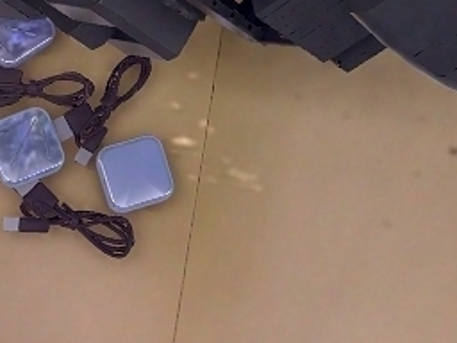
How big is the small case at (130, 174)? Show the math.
Actual size ≈ 3.6 cm
Edge pixels: (101, 183), (167, 164)
Apparent size = sqrt((167 - 101)^2 + (183 - 164)^2) = 69 px
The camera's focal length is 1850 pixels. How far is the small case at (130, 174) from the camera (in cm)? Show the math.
Depth = focal length * actual size / apparent size = 1850 * 3.6 / 69 = 96.5 cm
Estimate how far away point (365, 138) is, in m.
1.012
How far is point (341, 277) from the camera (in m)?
0.997
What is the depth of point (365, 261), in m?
1.000
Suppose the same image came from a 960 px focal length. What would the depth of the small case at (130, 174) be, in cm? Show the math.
Depth = focal length * actual size / apparent size = 960 * 3.6 / 69 = 50.1 cm
